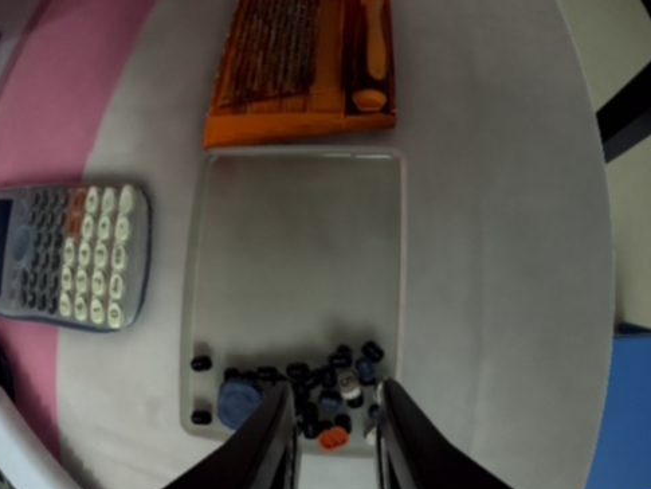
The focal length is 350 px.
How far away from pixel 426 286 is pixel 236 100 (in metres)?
0.121

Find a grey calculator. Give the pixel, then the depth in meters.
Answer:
[102,270], 0.140 meters

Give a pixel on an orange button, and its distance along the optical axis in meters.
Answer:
(340,437), 0.119 meters

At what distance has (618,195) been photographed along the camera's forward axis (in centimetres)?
66.7

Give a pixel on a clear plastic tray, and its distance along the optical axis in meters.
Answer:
[277, 290], 0.139 meters

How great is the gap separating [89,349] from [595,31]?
1404 mm

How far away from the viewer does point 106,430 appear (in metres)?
0.136

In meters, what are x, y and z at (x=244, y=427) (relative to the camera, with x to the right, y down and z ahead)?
(-0.017, 0.038, 0.064)

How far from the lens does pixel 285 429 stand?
7.3 centimetres

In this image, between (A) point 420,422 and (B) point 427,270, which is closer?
(A) point 420,422

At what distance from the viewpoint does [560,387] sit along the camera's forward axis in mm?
122

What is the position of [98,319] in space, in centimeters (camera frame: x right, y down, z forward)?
(-10.4, 3.4, 13.4)

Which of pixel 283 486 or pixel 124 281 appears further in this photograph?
pixel 124 281

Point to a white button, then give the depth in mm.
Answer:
(345, 390), 121 mm

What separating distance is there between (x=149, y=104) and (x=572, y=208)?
0.223 m

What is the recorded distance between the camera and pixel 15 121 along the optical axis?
18.1cm

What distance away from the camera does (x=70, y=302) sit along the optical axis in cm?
13.8

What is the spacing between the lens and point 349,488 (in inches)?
4.86

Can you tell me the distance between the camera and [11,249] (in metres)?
0.148

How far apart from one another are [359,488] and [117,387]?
0.400 ft

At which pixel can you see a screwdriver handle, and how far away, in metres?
(371, 46), 0.139 metres

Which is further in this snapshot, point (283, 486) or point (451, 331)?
point (451, 331)
